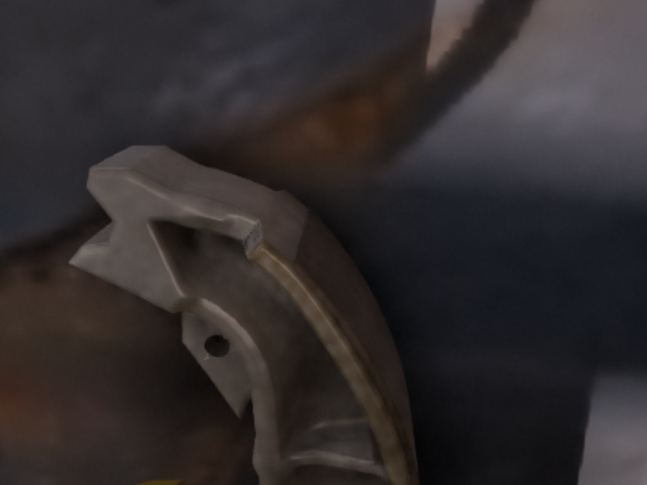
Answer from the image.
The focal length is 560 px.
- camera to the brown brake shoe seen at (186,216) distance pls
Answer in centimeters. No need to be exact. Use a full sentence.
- The camera's distance to the brown brake shoe seen at (186,216) comes out to 7 cm.
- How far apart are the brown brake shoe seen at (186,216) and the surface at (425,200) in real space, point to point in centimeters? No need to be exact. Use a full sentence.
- A straight line from the brown brake shoe seen at (186,216) to the surface at (425,200) would be 4 cm long.
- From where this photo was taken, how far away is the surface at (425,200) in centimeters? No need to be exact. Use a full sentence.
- Seen from the camera, the surface at (425,200) lies at a depth of 9 cm.
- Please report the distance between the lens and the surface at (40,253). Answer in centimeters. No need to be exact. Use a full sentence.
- From the viewpoint of this photo, the surface at (40,253) is 10 cm away.
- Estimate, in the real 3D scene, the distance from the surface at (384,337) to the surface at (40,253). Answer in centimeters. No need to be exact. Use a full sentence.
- The direct distance between the surface at (384,337) and the surface at (40,253) works out to 6 cm.
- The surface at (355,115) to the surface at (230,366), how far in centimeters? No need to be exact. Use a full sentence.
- The vector from the surface at (355,115) to the surface at (230,366) has a length of 4 cm.
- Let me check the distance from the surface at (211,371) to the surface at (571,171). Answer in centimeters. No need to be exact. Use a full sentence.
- The actual distance between the surface at (211,371) and the surface at (571,171) is close to 6 cm.
